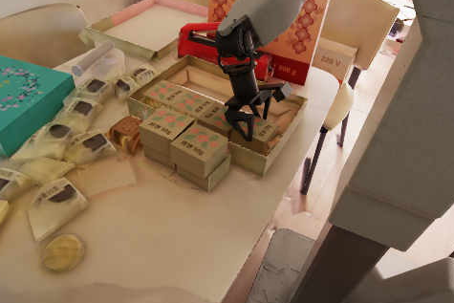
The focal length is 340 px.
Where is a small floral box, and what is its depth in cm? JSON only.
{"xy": [193, 143], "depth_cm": 69.2}
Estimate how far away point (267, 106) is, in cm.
82.5
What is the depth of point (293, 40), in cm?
98.8
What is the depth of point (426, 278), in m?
0.785
